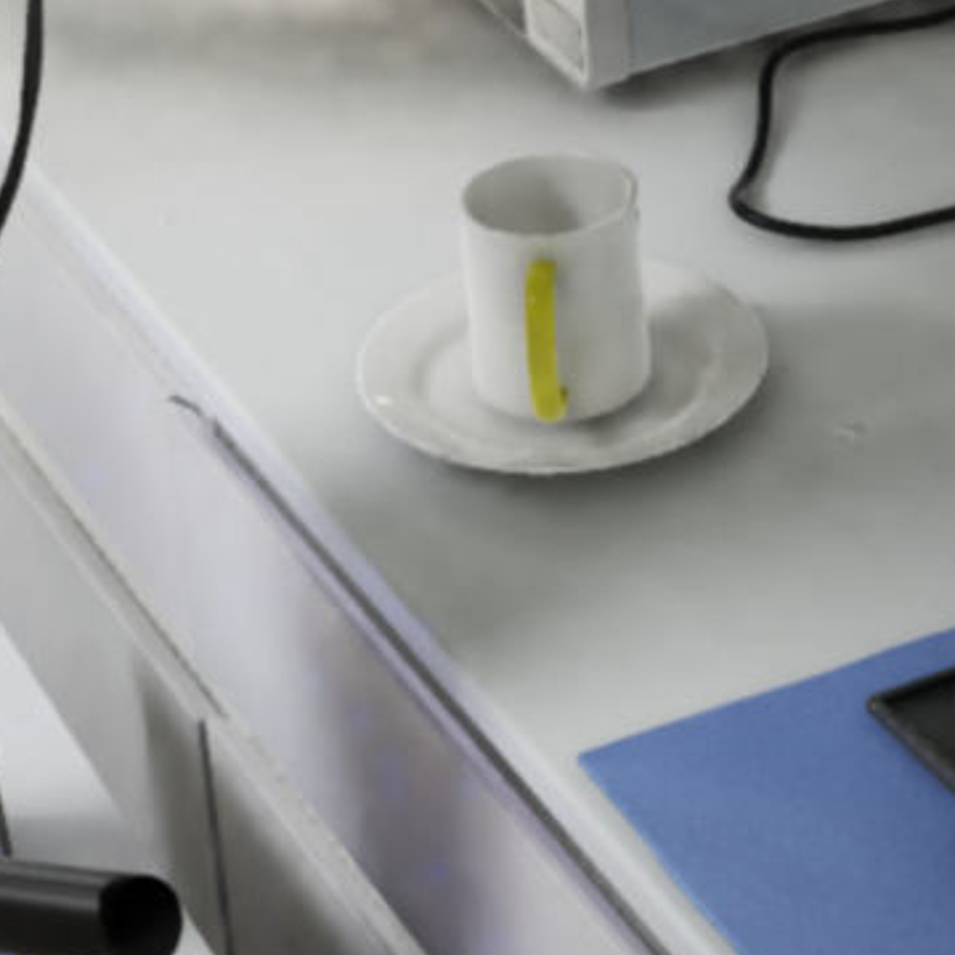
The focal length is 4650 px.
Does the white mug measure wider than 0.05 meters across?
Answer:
yep
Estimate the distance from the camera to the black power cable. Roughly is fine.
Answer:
~2.3 meters
